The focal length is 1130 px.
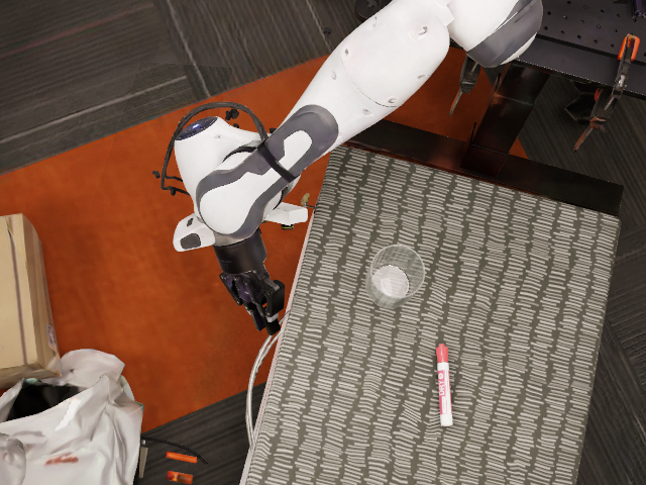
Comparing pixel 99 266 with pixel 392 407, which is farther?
pixel 99 266

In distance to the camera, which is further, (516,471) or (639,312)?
(639,312)

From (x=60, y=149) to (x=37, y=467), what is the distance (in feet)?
2.28

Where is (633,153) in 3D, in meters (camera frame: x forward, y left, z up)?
(2.453, -0.674, 0.194)

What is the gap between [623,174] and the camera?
8.000ft

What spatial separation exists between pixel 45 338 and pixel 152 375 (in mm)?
225

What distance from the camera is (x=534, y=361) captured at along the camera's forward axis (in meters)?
1.72

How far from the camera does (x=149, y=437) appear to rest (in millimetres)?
2216

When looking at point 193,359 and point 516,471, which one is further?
point 193,359

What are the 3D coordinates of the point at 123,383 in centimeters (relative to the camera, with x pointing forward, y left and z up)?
(217.9, 38.4, -27.1)

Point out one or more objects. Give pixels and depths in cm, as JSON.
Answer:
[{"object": "clear glass", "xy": [385, 275], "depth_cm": 173.5}, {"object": "red marker", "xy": [442, 396], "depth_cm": 168.0}]

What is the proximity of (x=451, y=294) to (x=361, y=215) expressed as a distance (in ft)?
0.61

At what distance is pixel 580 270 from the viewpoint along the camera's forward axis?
1.77 meters

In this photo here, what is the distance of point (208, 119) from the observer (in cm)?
161.1

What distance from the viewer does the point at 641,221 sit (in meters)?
2.41

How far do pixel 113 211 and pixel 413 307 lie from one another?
2.782ft

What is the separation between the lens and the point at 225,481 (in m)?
2.20

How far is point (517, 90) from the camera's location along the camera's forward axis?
194.3 centimetres
